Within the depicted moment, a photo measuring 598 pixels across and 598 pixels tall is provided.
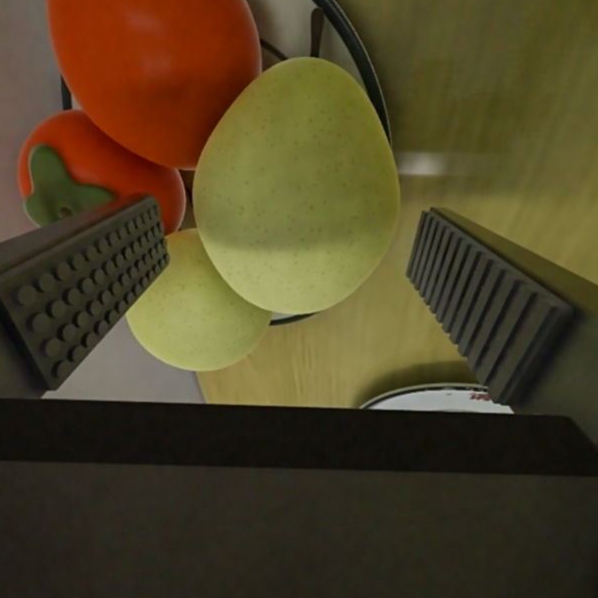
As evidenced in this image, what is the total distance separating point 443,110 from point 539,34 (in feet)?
0.11

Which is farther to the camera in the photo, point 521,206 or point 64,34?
point 521,206

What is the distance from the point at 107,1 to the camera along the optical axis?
78 mm

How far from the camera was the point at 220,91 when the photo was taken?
95 mm

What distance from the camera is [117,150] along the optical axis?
0.406ft

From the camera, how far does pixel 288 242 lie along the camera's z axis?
0.262ft

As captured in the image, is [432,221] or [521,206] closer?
[432,221]

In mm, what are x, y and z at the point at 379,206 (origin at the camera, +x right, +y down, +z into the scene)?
(23, -27, 84)

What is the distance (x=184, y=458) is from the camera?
2.1 centimetres

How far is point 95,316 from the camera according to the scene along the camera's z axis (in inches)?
2.43

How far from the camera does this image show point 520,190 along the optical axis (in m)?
0.12

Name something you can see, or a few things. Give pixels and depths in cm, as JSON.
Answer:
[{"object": "yellow pear", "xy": [291, 149], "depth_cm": 7.4}]

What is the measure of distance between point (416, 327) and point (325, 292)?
0.336 ft

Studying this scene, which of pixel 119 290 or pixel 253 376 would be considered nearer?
pixel 119 290

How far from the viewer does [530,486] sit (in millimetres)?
20

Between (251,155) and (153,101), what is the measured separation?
0.149 ft

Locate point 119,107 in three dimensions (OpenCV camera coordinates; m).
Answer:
(-0.059, -0.064, 0.095)

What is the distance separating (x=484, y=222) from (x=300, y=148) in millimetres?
102
